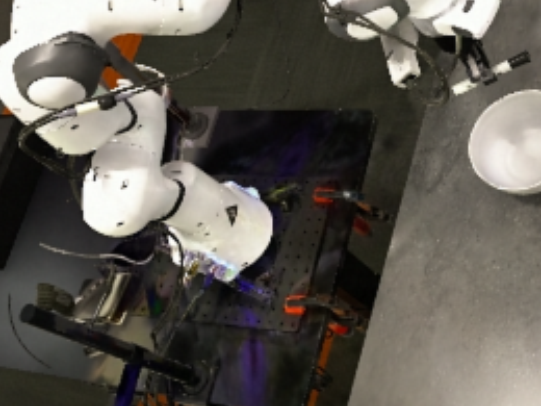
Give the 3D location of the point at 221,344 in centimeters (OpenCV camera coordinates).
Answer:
(-8.8, 26.3, 174.0)

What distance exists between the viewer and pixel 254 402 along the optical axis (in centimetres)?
164.9

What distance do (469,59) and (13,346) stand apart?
1.221m

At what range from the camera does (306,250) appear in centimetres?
170.4

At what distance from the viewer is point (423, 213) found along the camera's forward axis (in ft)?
4.842

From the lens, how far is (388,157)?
2.778 metres

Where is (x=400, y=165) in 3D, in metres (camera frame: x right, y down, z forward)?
(0.395, -0.113, 2.740)

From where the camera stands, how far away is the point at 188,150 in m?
1.991

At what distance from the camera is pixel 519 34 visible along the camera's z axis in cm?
151.3

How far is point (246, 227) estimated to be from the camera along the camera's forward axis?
5.482ft

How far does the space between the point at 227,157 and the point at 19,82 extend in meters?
0.802

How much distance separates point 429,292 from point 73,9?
2.204ft

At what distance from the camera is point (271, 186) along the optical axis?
1813 mm

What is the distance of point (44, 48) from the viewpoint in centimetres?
113.5

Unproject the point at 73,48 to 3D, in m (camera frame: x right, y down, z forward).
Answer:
(-0.235, -0.187, 1.137)
